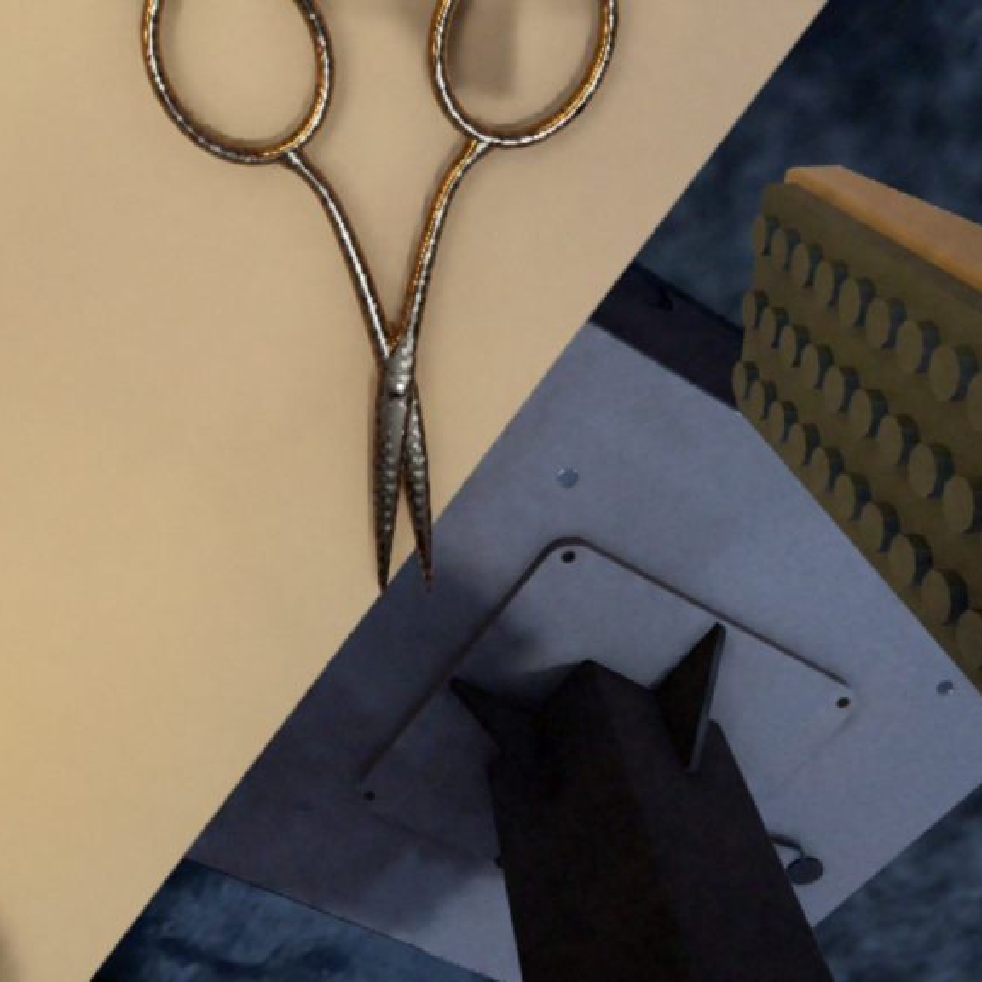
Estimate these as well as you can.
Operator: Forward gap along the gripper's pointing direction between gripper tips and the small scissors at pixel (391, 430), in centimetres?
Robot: 5.4
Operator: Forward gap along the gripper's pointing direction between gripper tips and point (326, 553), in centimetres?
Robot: 5.9
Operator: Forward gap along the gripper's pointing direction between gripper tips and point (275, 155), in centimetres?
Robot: 5.2
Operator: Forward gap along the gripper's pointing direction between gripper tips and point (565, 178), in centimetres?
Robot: 5.6
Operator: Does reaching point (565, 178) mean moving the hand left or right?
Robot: right
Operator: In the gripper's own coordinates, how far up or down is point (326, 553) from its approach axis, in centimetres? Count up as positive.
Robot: -6.2
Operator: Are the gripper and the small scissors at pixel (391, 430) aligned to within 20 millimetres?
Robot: No.
